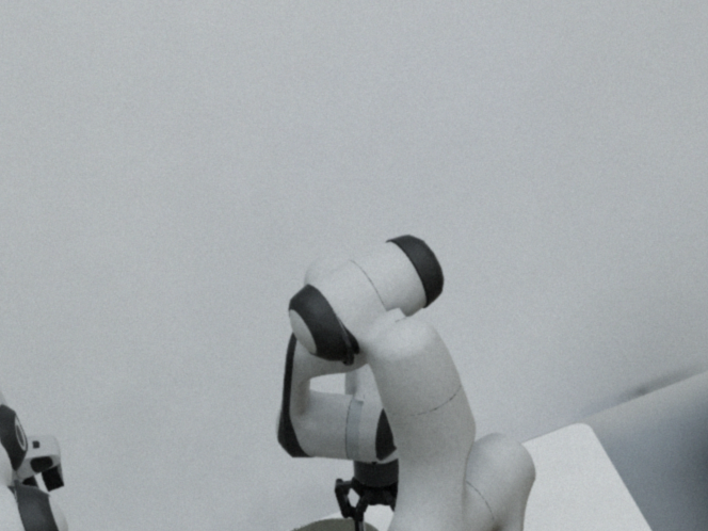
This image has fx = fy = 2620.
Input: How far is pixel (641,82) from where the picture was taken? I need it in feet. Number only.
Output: 13.6
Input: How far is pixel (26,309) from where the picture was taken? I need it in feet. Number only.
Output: 13.4
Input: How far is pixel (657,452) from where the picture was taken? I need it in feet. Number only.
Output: 14.7
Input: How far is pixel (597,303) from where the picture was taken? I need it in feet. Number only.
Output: 14.1
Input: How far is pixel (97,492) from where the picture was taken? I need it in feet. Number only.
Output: 14.0
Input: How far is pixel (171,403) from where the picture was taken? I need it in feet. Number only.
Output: 13.8
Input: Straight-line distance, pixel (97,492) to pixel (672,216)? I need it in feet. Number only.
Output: 3.4
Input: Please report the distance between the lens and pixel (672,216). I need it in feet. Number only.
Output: 14.0
